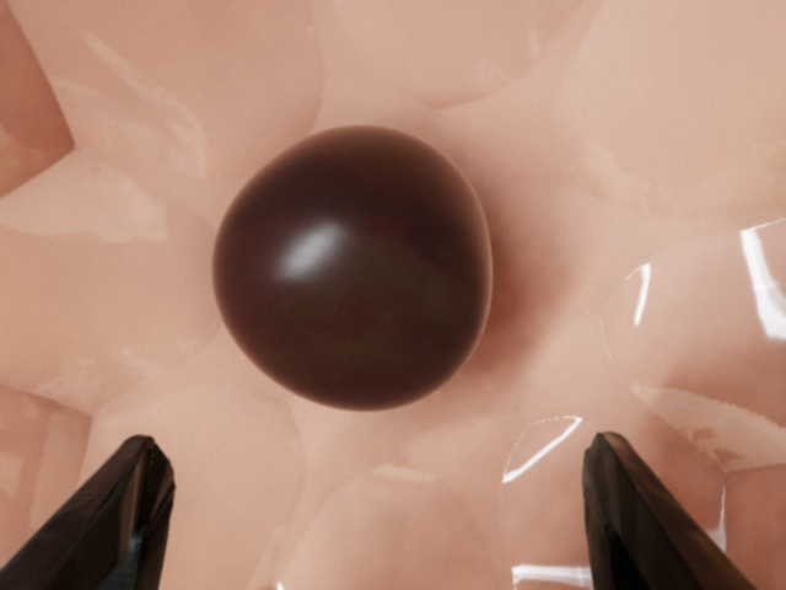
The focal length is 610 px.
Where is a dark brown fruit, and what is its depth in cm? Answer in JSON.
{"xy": [335, 235], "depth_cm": 10.3}
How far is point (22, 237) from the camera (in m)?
0.14
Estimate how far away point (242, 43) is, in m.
0.14
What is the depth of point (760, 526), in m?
0.15
